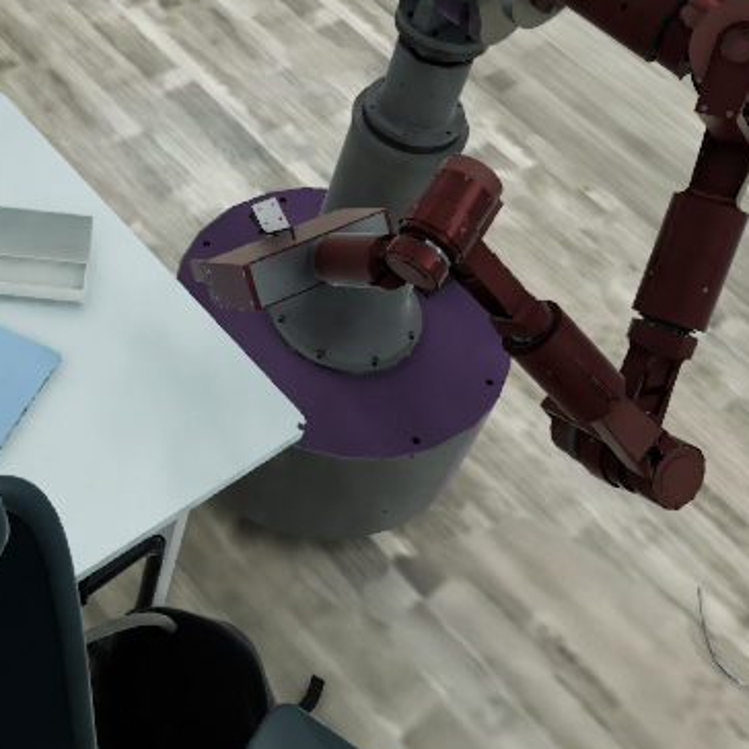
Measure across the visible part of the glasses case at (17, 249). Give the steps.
Physical span ≈ 9.7 cm
Endpoints: (13, 293), (22, 208)
Apparent span = √((22 − 13)² + (293 − 208)²) = 85 px
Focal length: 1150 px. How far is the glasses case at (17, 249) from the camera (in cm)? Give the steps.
Depth = focal length × physical span / apparent span = 1150 × 9.7 / 85 = 131.2 cm
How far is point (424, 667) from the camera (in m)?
1.84
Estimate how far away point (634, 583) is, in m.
2.00
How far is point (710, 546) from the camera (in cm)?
206.6
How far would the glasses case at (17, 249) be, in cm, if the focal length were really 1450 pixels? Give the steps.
Depth = focal length × physical span / apparent span = 1450 × 9.7 / 85 = 165.5 cm
